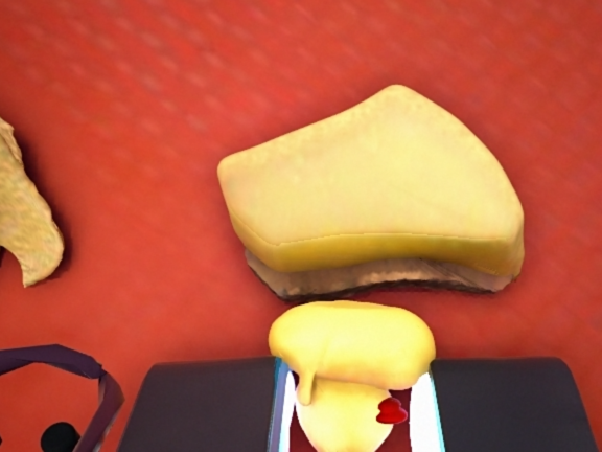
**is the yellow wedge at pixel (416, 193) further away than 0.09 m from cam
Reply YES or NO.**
YES.

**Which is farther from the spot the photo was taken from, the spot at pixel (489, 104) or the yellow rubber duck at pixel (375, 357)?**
The spot at pixel (489, 104).

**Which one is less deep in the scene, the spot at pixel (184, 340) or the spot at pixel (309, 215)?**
The spot at pixel (309, 215).

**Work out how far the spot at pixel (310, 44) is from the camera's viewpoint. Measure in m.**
0.162 m.

